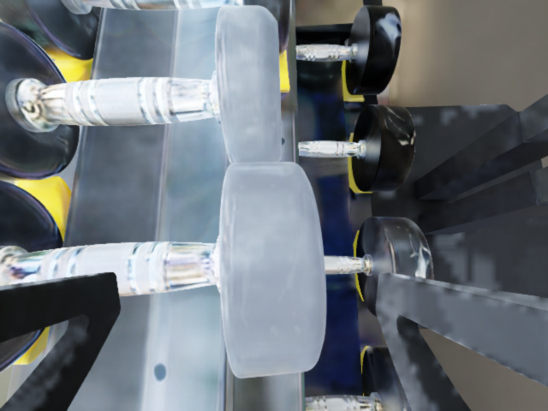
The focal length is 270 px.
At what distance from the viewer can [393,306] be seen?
0.250ft

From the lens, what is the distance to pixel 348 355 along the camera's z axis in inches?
21.44

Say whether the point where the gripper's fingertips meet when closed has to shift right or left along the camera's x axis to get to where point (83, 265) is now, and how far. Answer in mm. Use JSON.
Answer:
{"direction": "left", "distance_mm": 102}

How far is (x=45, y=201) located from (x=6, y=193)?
0.187 feet

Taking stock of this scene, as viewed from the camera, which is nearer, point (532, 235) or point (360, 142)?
point (360, 142)

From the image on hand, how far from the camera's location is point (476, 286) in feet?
2.25

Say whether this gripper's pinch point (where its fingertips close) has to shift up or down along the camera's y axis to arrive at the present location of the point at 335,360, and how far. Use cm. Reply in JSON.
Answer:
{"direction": "down", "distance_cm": 28.1}

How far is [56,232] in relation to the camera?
225 mm

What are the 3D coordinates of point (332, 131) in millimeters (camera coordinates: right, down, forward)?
(139, -176, 652)

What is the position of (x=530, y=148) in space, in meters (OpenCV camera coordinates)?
(0.394, -0.088, 0.422)

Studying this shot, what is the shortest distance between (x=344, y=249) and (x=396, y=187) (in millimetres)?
166

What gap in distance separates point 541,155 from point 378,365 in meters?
0.44

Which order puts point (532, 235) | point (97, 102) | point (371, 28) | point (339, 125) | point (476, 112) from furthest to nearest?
point (476, 112) > point (532, 235) > point (339, 125) > point (371, 28) > point (97, 102)

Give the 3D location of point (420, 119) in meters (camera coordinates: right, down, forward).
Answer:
(0.424, -0.248, 0.793)

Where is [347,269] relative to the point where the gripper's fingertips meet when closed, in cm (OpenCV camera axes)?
(14.0, 8.7, 40.4)

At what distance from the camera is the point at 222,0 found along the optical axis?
23.2cm

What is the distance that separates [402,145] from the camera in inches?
18.83

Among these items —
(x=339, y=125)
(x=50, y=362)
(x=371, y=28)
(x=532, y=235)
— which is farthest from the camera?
(x=532, y=235)

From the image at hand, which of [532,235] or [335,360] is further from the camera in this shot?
[532,235]

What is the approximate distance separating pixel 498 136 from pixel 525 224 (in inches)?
16.51

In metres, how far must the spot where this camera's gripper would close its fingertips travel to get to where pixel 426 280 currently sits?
0.05

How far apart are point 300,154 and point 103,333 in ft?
1.66

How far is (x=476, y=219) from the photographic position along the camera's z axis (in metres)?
0.51

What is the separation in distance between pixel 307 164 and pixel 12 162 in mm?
519

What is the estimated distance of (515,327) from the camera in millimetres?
40

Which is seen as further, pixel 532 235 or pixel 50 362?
pixel 532 235

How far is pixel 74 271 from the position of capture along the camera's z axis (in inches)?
6.22
